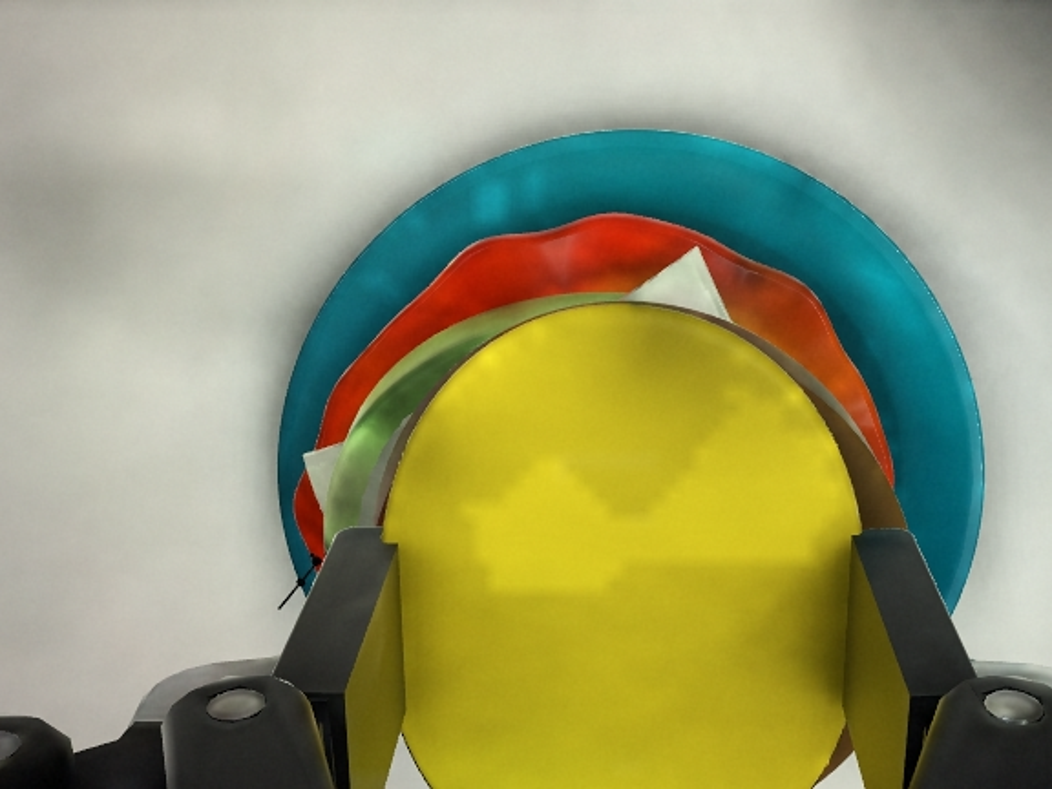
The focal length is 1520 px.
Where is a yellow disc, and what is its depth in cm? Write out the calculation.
Pixel: (696, 570)
Edge pixels: (398, 546), (851, 546)
Apparent size = 851 - 398 = 453 px
True size ≈ 4.9 cm
Distance = focal length * true size / apparent size = 1520 * 4.9 / 453 = 16.4 cm
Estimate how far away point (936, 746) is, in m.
0.119
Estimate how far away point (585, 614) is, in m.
0.167
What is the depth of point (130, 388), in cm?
22.6
